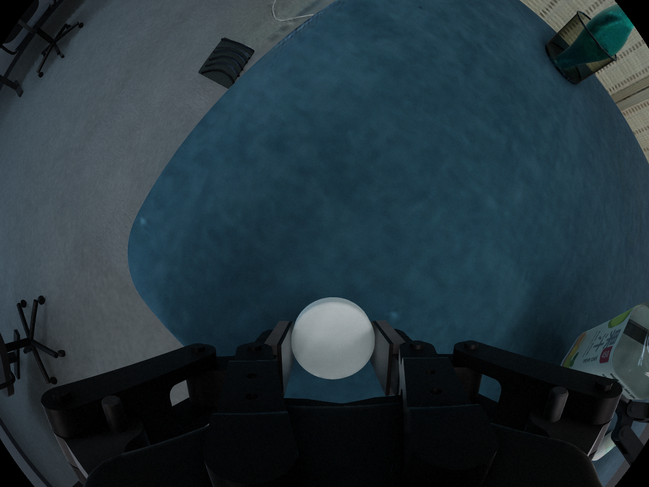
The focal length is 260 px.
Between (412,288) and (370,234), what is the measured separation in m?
0.057

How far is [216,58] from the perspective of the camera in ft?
3.181

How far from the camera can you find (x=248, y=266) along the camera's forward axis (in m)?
0.205

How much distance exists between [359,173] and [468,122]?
0.421 ft

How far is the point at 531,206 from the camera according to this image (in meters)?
0.208

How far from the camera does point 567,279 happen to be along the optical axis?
0.207 meters

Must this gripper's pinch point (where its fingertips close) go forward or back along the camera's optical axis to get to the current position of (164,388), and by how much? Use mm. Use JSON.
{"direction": "back", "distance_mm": 66}

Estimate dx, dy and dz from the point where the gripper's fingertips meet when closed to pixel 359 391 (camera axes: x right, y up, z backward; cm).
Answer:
(2.7, -8.2, -8.5)

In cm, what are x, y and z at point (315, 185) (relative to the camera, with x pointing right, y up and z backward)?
(-0.7, 4.7, -20.7)

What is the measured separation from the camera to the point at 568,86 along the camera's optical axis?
21.4 cm

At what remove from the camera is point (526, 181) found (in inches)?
8.23

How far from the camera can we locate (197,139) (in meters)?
0.208

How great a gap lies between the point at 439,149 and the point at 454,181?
3.2 cm

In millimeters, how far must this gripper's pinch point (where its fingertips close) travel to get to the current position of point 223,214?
144

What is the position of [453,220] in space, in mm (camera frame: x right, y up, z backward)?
(112, 20, -207)

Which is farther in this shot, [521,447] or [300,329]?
[300,329]

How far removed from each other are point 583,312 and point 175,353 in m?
0.403

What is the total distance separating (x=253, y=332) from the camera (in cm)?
20.4

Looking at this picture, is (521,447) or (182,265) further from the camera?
(182,265)

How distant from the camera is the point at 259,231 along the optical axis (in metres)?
0.206

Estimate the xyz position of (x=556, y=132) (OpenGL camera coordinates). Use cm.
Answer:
(28.8, 13.8, -21.1)

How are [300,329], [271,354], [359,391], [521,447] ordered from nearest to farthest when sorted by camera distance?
[521,447] < [271,354] < [300,329] < [359,391]

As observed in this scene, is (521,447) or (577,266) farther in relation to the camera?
(577,266)

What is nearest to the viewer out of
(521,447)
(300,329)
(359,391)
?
(521,447)

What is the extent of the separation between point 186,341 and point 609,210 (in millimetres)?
550

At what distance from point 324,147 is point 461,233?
5.47 inches

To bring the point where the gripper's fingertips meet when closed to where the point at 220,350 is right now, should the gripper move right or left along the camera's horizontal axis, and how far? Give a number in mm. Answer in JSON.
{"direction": "left", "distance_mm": 95}
